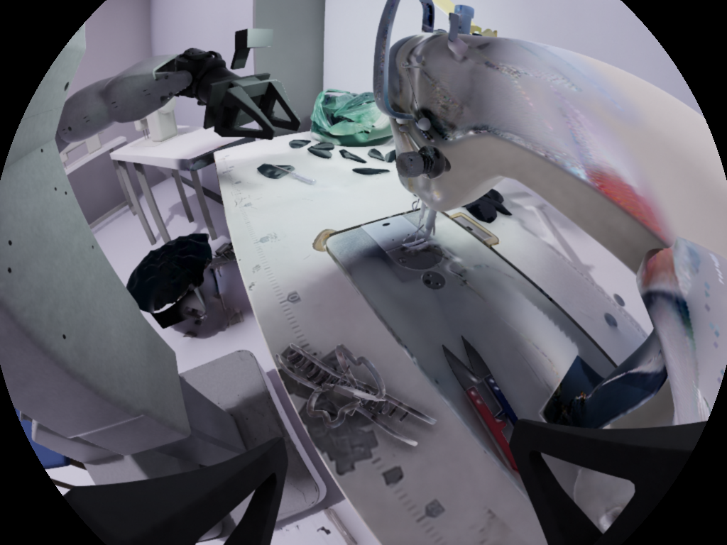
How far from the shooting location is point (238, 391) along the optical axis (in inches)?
24.02

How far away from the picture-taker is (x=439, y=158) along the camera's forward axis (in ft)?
0.504

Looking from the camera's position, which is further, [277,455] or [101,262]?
[101,262]

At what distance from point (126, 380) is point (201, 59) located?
1.426 feet

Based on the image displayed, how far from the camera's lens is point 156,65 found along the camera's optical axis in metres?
0.200

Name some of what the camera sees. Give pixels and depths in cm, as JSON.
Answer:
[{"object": "green plastic bag", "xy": [367, 120], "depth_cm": 47.7}]

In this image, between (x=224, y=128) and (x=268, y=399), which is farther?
(x=268, y=399)

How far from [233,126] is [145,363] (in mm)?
325

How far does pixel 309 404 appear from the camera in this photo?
12.5 cm

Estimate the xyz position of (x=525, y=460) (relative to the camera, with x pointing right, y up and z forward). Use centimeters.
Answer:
(6.0, -6.9, 6.4)

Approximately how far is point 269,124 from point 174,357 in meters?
0.394

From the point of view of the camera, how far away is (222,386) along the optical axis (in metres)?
0.613

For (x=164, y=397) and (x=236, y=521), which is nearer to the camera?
(x=164, y=397)

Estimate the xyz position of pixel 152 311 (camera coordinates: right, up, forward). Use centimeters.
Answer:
(-74.8, -14.0, 69.8)

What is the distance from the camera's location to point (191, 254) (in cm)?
85.3

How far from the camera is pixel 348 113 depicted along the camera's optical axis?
488mm

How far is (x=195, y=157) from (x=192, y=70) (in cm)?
39.0

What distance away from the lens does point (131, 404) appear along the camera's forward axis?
16.7cm
